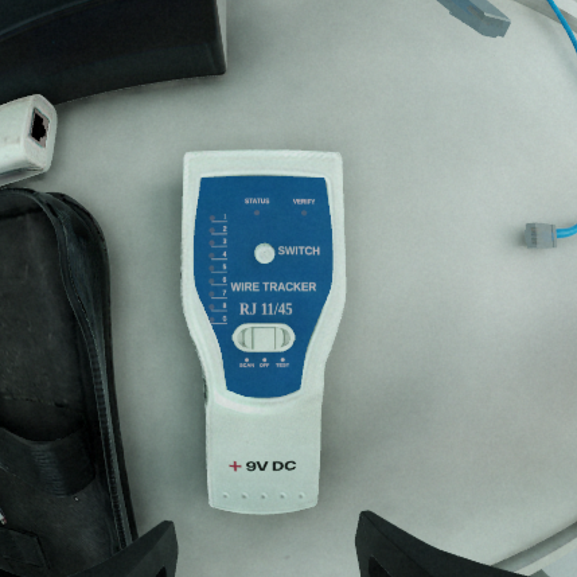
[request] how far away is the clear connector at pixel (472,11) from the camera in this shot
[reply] 63 mm.
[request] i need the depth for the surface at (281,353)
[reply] 104 mm.
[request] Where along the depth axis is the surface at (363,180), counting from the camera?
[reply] 135 mm.
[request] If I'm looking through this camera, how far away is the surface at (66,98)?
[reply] 117 mm.
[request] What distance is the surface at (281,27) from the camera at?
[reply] 133 mm.
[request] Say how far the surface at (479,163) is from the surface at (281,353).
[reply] 131 mm.
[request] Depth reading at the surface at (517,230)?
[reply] 143 mm.
